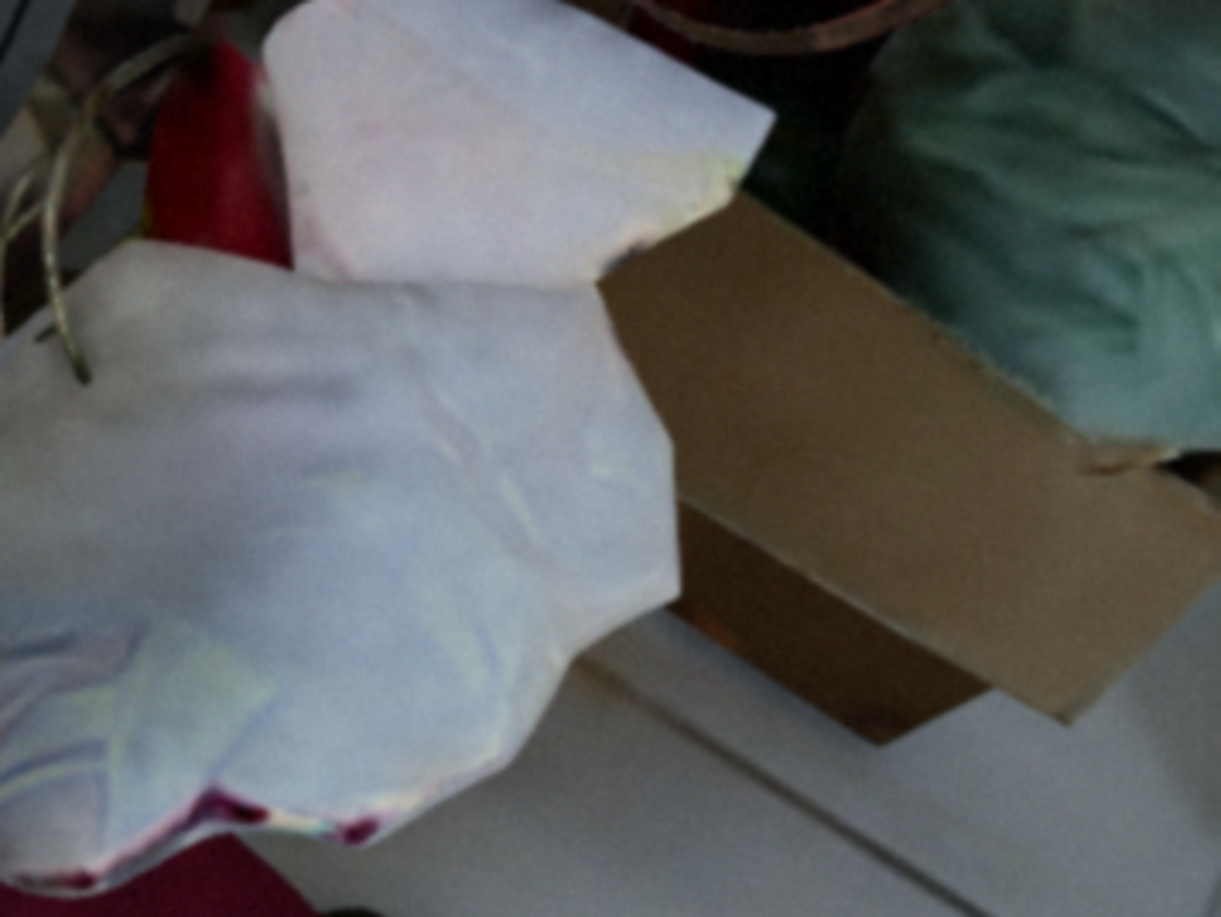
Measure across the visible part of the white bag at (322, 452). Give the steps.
True span: about 21.8 cm
Edges: (91, 267), (575, 656)
Span in the image = sqrt((575 - 91)^2 + (656 - 267)^2) = 621 px
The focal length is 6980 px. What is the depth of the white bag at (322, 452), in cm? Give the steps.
Distance = focal length * true span / span in the image = 6980 * 21.8 / 621 = 245.0 cm
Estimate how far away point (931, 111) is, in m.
2.645
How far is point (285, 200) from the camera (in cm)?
246.8
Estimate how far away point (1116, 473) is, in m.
2.624
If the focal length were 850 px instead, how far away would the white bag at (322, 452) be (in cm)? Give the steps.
Distance = focal length * true span / span in the image = 850 * 21.8 / 621 = 29.8 cm
